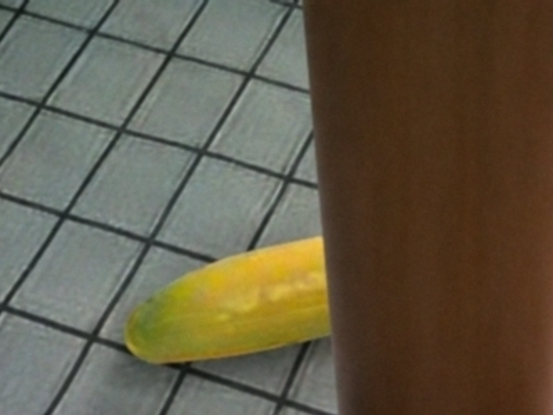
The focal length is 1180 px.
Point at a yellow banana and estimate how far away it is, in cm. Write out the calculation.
Pixel: (282, 293)
Edge pixels: (217, 261), (237, 355)
Span in pixels = sqrt((237 - 217)^2 + (355 - 261)^2) = 96 px
Real span ≈ 3.5 cm
Distance from the camera = focal length * real span / span in pixels = 1180 * 3.5 / 96 = 43.0 cm
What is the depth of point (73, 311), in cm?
44.1
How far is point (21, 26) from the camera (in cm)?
52.5
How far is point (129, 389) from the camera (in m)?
0.423
